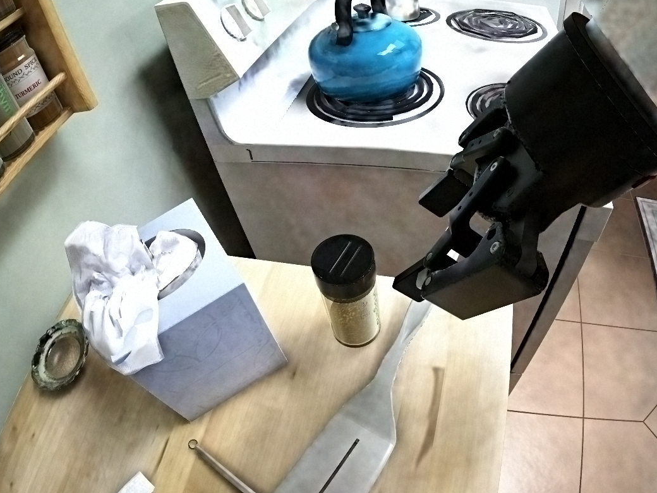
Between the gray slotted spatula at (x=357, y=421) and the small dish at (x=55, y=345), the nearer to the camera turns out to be the gray slotted spatula.
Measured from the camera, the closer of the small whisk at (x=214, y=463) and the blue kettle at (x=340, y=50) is the small whisk.
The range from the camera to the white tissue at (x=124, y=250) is 291 mm.
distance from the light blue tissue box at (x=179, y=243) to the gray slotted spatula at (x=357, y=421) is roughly 205 mm
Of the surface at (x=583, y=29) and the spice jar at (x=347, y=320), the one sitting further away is the spice jar at (x=347, y=320).
